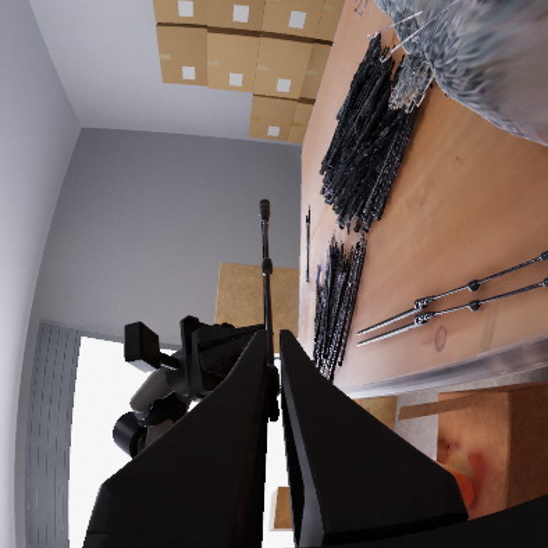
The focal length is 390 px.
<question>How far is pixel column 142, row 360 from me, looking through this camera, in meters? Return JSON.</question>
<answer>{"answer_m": 0.359}</answer>
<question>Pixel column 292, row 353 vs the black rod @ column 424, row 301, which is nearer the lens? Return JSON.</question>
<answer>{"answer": "pixel column 292, row 353"}</answer>
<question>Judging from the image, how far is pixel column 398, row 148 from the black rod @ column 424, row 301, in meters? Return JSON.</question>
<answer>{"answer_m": 0.169}</answer>
